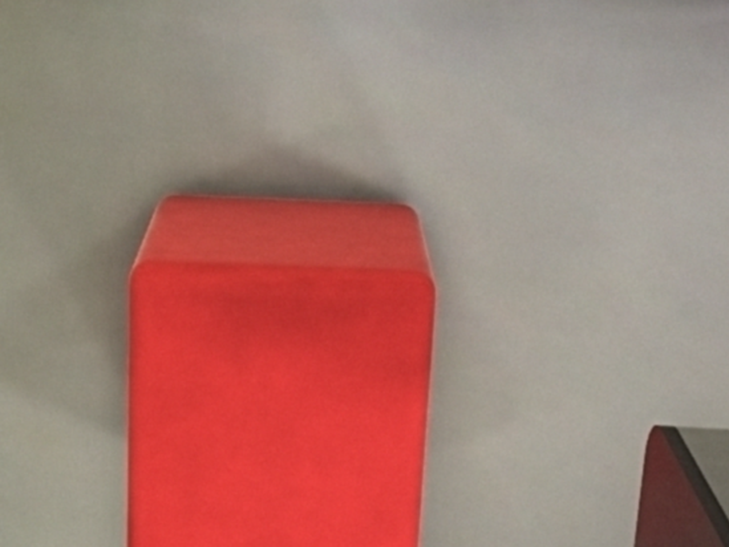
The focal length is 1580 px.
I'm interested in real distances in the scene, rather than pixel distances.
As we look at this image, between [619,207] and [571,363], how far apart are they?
2.3 centimetres

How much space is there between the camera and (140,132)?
0.702ft

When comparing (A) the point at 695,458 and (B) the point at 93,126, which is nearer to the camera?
(A) the point at 695,458

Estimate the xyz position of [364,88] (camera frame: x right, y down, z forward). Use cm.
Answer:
(0.0, -2.5, 21.3)

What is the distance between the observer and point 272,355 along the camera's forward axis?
0.184 metres

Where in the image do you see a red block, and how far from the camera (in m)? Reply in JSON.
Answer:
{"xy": [259, 478], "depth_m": 0.189}

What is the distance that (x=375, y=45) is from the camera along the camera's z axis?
211 millimetres

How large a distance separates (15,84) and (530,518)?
96 millimetres

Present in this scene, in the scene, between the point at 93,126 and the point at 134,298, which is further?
the point at 93,126

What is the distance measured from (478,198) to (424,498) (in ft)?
0.149

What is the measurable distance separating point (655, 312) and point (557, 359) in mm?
15

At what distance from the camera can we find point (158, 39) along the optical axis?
0.210 m

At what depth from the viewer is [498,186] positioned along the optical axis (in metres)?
0.217

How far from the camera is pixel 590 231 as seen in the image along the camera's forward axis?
0.220m

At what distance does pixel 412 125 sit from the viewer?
215mm

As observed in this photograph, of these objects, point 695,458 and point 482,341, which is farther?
point 482,341

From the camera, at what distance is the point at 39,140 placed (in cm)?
21.4

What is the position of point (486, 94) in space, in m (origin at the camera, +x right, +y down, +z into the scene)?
(0.016, -0.024, 0.214)
